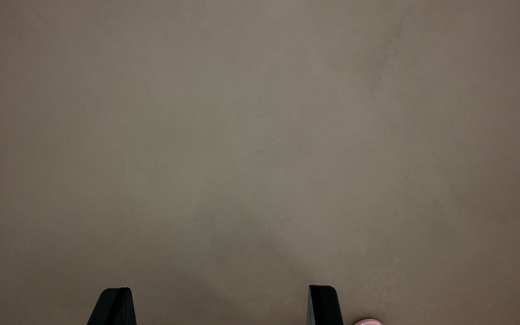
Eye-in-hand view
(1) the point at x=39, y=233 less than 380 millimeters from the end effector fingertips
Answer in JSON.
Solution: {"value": true}
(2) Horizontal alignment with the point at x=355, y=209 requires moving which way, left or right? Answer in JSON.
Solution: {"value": "right"}
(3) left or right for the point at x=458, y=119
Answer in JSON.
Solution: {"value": "right"}
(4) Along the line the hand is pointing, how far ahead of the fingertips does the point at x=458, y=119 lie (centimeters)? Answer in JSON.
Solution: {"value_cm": 17.8}
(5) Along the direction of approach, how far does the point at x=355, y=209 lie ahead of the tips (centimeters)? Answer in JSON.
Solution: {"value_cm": 16.9}
